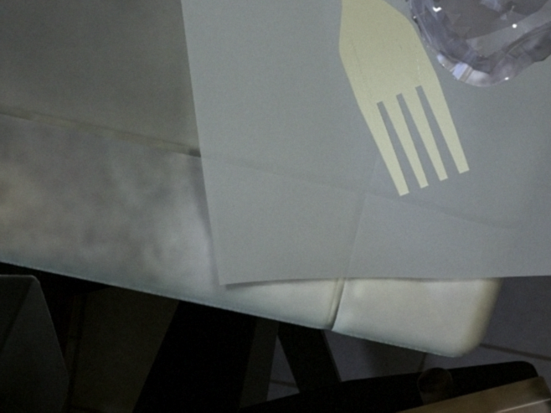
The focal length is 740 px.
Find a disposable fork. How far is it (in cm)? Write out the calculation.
Pixel: (389, 71)
Edges: (344, 68), (420, 39)
Span in pixels = √((420 - 344)² + (68 - 39)²) = 81 px
Physical span ≈ 2.4 cm
Distance from the camera = focal length × physical span / span in pixels = 740 × 2.4 / 81 = 21.9 cm
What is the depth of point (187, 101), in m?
0.235
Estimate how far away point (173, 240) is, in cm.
24.6
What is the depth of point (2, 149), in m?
0.241
